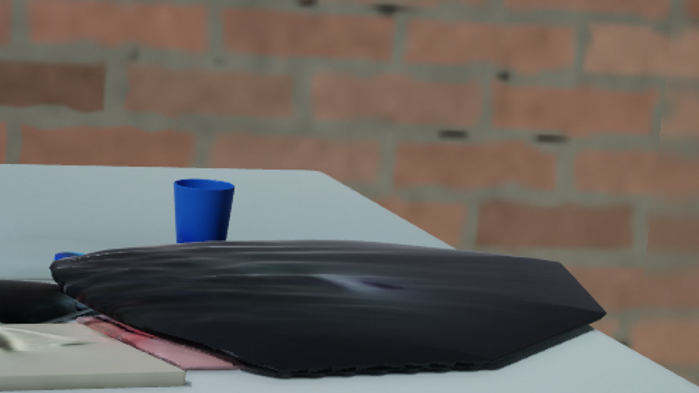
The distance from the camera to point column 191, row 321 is 1.16 m.
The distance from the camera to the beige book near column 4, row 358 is 1.08 m.
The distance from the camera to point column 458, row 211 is 2.25 m.
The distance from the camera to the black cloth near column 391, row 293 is 1.30 m.
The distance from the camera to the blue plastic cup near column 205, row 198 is 1.44 m.
